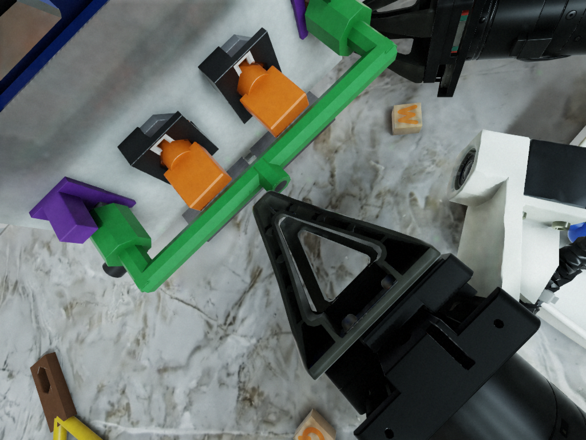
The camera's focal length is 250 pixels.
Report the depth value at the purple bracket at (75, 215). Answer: 137 millimetres.
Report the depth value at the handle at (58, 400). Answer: 307 millimetres.
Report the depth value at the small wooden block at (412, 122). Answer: 272 millimetres.
